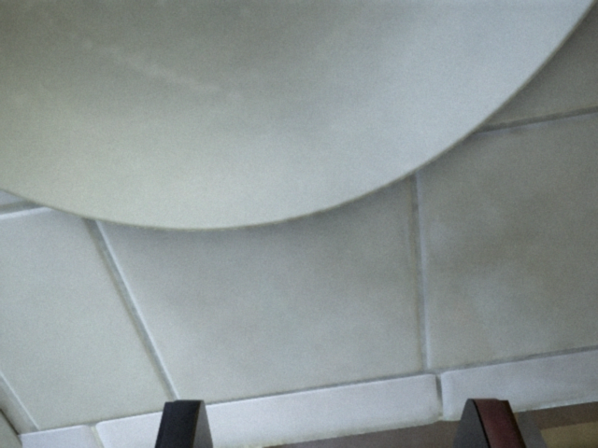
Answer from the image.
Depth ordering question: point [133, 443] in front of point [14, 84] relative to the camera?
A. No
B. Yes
A
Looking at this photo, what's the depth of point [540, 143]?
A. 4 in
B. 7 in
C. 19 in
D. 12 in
B
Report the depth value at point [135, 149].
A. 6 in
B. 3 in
A
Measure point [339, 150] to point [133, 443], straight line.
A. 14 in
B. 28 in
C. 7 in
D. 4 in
C
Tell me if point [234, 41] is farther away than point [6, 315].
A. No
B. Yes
A
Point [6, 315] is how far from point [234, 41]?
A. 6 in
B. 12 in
A
